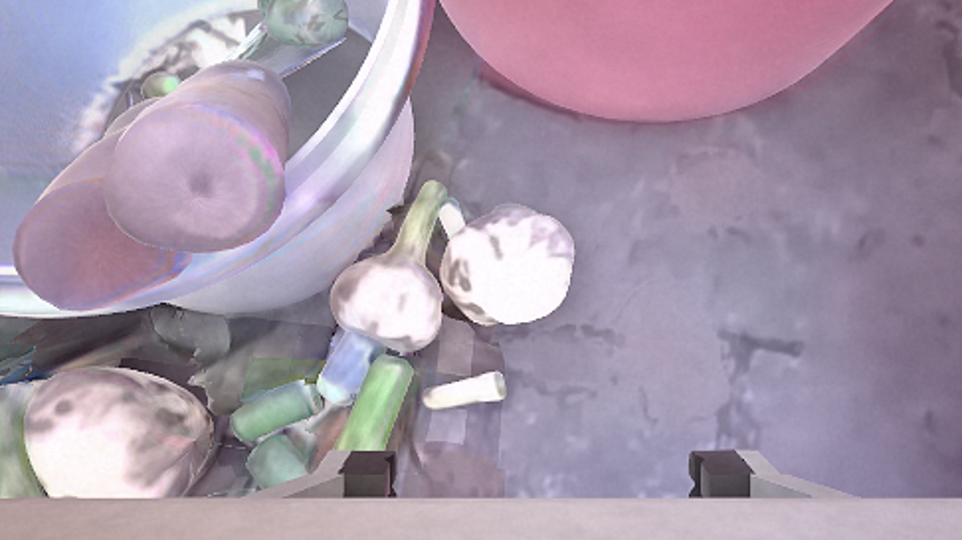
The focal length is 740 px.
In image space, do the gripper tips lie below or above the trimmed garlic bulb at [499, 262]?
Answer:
Below.
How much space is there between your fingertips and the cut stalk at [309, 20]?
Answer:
17.0 cm.
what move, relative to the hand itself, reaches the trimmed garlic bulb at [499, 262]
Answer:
Left: 1.1 cm, up: 4.0 cm, forward: 10.0 cm.
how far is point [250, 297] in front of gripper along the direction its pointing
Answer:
10.1 cm.
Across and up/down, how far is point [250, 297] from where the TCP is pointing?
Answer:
Left: 10.2 cm, up: 2.7 cm.
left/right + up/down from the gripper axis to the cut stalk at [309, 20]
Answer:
Left: 7.7 cm, up: 12.5 cm.
